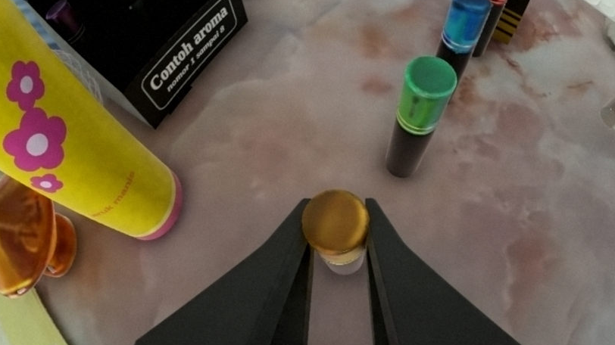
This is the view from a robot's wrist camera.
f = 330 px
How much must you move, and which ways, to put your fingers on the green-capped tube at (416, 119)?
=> Right 1.2 in, up 0.8 in and forward 1.1 in
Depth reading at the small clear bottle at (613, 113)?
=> 7.2 in
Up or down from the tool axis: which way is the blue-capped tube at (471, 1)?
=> Up
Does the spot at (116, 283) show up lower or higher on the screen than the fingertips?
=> Lower
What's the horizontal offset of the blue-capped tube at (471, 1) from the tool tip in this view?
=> Right 2.3 in
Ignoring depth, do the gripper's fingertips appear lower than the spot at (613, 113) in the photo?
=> Yes
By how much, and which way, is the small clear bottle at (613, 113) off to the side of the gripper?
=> Right 7.6 in
